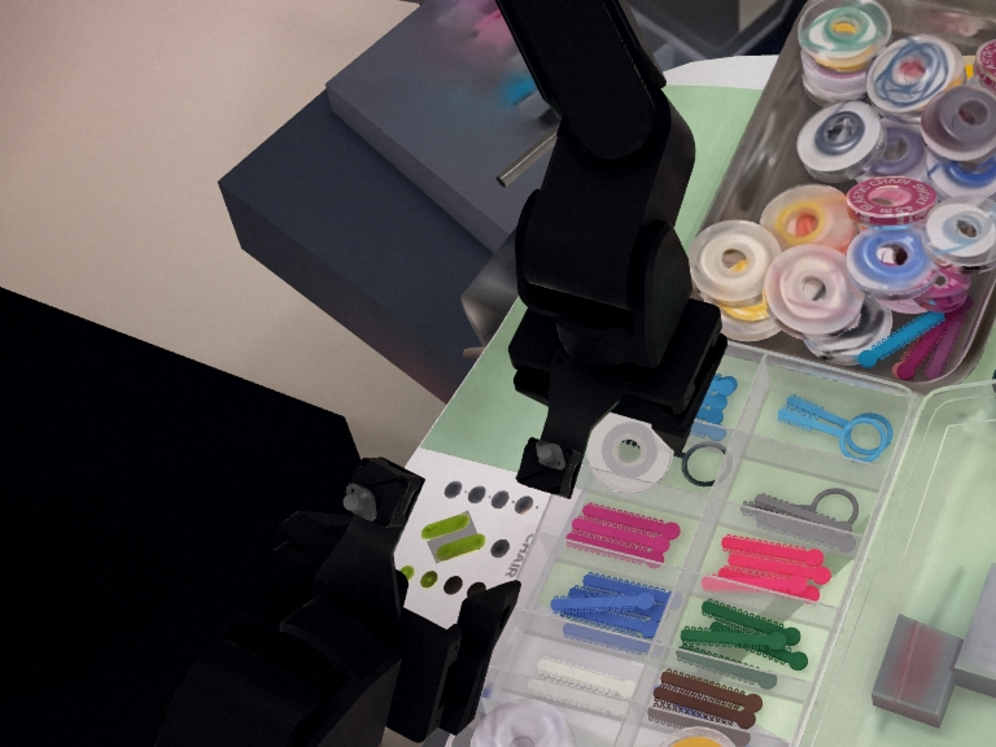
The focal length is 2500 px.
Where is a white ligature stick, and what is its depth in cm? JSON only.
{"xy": [602, 684], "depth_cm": 138.3}
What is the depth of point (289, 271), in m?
2.206
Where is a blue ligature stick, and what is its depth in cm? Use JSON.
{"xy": [615, 585], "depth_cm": 141.4}
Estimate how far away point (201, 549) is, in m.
2.180
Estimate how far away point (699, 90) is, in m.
1.618
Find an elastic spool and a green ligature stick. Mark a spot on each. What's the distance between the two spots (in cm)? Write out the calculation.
Elastic spool: pixel (903, 276), depth ≈ 145.6 cm
Green ligature stick: pixel (790, 633), depth ≈ 138.3 cm
Offset across the image ≈ 21.2 cm
Depth offset = 145.6 − 138.3 = 7.3 cm
Straight-line distance = √(offset across the image² + depth offset²) = √(21.2² + 7.3²) = 22.4 cm
